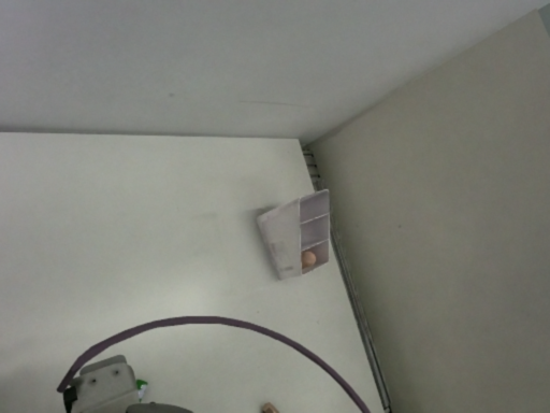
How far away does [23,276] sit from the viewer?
51.1 cm

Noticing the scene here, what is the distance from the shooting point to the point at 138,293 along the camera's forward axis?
60.2 cm

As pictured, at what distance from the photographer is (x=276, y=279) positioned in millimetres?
794

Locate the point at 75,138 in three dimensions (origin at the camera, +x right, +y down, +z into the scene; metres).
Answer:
(-0.322, -0.110, 0.612)

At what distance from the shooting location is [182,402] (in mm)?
596

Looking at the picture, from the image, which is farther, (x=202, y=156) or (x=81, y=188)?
(x=202, y=156)

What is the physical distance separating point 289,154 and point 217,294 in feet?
1.33

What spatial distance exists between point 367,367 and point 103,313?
0.62 m

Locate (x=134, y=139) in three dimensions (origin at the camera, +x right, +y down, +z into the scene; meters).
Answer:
(-0.251, -0.120, 0.679)

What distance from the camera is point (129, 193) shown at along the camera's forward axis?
25.30 inches

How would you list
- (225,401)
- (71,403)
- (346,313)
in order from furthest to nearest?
(346,313), (225,401), (71,403)

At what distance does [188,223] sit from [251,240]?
145 mm

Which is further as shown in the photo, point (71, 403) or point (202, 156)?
point (202, 156)

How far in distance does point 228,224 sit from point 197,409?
12.86 inches

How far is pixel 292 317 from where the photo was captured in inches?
31.14

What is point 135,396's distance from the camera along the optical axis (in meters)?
0.34

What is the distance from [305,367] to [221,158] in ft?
1.52

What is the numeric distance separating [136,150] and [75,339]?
32.3cm

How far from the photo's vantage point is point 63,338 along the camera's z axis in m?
0.52

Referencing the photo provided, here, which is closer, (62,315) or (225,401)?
(62,315)

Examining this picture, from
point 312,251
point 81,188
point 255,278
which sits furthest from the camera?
point 312,251

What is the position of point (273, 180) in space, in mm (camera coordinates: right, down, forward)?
(-4, -61, 876)

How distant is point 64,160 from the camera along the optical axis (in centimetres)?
59.1
